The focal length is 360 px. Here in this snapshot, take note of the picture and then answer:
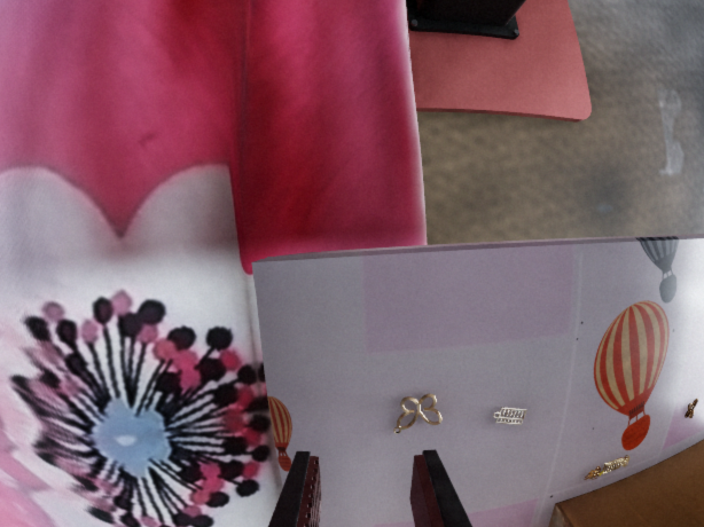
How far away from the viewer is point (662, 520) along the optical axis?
0.360 feet

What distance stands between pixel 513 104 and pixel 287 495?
0.599 meters

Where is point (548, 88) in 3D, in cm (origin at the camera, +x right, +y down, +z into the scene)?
(33.3, -29.9, 50.1)

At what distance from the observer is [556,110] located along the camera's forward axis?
19.91 inches

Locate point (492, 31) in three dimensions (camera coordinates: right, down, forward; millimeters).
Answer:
(231, -385, 480)

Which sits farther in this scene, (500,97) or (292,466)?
(500,97)

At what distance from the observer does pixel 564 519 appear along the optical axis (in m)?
0.144

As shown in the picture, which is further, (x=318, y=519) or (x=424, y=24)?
(x=424, y=24)

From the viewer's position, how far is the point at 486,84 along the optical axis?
1.649 ft

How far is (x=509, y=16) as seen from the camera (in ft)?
1.451

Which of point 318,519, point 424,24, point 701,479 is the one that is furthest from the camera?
point 424,24

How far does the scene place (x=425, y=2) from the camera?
0.437m

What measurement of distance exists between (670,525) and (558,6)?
2.515ft

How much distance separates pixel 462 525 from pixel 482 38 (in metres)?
0.639

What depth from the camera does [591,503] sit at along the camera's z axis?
0.484 ft

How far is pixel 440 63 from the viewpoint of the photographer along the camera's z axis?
499 mm

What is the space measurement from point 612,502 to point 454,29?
621 mm
